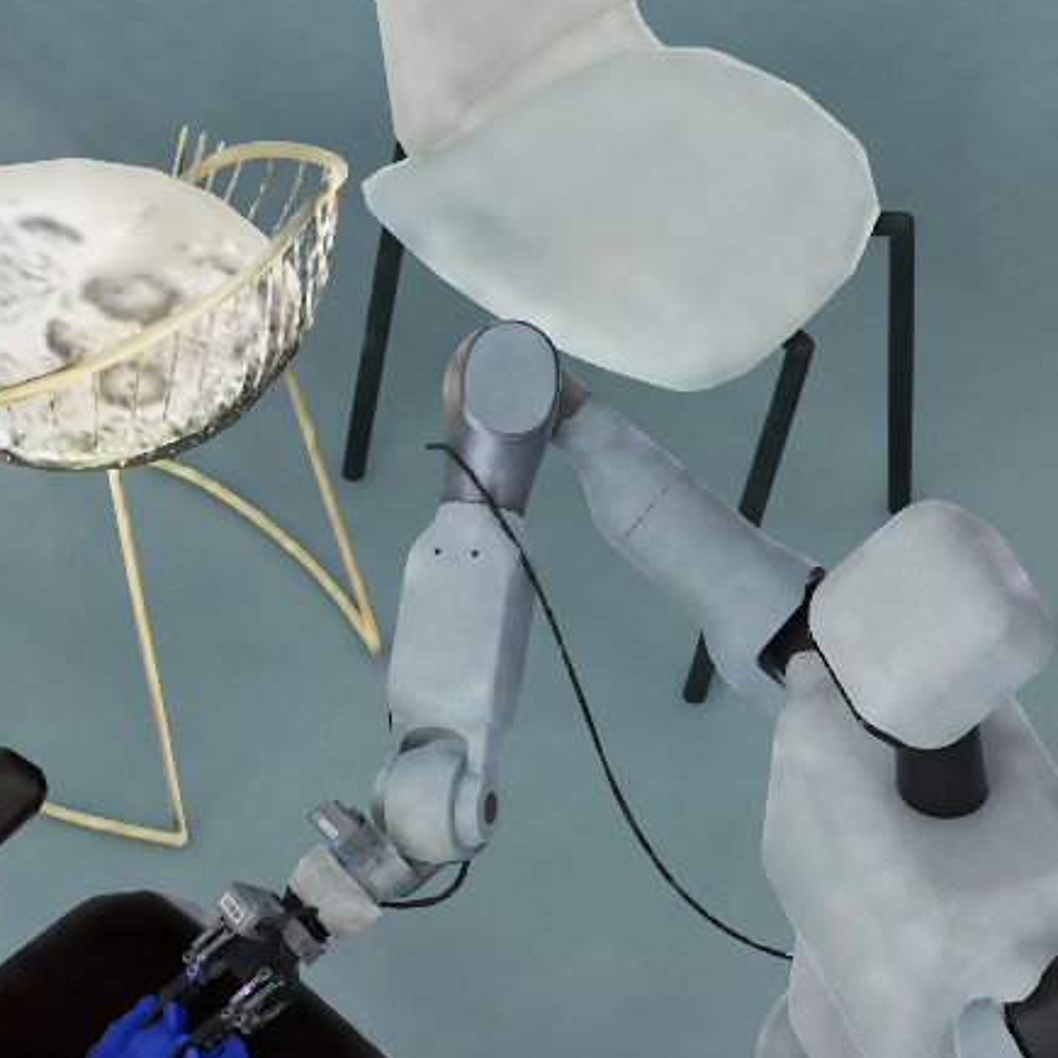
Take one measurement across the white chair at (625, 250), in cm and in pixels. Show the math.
True size ≈ 52.9 cm
Endpoints: (379, 234), (914, 269)
Size in pixels = √((914 − 379)² + (269 − 234)²) = 536 px
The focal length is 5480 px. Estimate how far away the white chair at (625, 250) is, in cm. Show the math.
Depth = focal length × true size ÷ size in pixels = 5480 × 52.9 ÷ 536 = 540.8 cm
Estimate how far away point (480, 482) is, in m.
4.478
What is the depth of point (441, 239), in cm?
525.7
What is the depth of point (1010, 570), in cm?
414.2
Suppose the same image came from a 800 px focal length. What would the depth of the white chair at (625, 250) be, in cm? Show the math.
Depth = focal length × true size ÷ size in pixels = 800 × 52.9 ÷ 536 = 79.0 cm
